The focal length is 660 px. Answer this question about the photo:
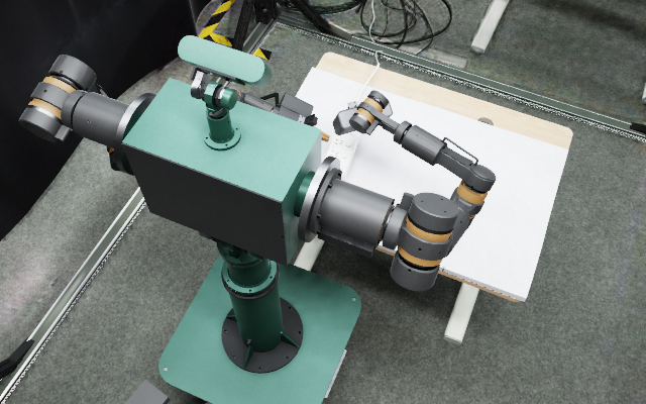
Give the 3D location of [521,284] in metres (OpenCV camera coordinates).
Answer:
(0.501, 0.208, 1.665)

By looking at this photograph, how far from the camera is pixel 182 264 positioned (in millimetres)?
2435

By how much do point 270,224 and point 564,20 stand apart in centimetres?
244.6

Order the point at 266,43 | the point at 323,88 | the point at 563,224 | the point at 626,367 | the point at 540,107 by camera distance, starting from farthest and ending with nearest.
the point at 266,43, the point at 540,107, the point at 563,224, the point at 626,367, the point at 323,88

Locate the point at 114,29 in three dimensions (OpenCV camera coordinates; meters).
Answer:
(-0.818, -0.675, 2.587)

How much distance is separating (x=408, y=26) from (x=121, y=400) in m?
2.030

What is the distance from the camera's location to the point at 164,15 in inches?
107.34

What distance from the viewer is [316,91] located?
6.569ft

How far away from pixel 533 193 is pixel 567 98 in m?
1.225

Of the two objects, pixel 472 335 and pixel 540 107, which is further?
pixel 540 107

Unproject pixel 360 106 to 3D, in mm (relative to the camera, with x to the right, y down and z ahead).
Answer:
(89, -224, 1547)

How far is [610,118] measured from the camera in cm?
274.0

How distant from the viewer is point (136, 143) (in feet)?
3.861

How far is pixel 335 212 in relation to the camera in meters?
1.175

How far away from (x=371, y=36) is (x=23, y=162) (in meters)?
1.592

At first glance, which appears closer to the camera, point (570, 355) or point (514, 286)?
point (514, 286)

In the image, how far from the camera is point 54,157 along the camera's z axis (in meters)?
2.552

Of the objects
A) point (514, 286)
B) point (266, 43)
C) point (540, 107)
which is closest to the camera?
point (514, 286)

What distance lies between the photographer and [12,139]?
2303 mm

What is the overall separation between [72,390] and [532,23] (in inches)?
98.51

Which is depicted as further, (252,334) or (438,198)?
(252,334)

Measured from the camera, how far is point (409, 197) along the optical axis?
1.158m

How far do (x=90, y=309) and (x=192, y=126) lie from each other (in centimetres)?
138.6
